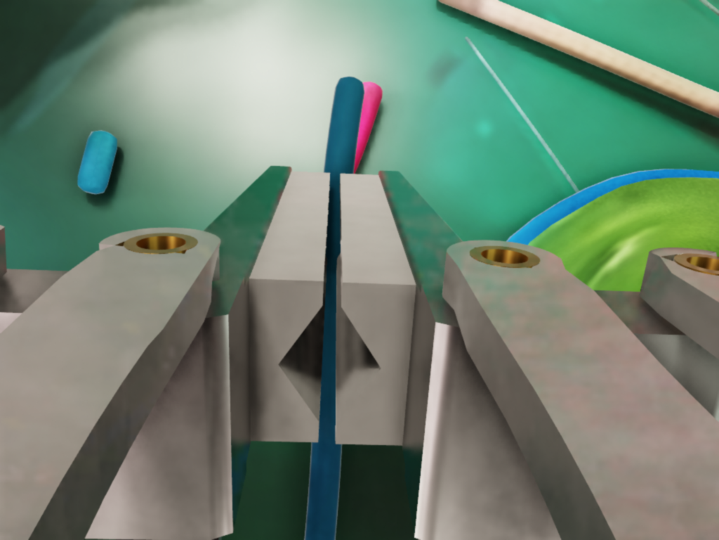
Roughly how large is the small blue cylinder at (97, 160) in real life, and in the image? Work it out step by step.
True size ~ 1.7 cm
Endpoints: (89, 193), (105, 131)
Apparent size = sqrt((105 - 89)**2 + (193 - 131)**2) = 64 px
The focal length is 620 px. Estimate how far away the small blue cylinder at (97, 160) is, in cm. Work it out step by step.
Distance from the camera = focal length * true size / apparent size = 620 * 1.7 / 64 = 16.5 cm
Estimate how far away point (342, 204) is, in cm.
9.5
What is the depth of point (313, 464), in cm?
12.2
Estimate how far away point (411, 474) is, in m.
0.06
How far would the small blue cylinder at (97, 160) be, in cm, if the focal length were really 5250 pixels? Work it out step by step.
Distance from the camera = focal length * true size / apparent size = 5250 * 1.7 / 64 = 139.5 cm
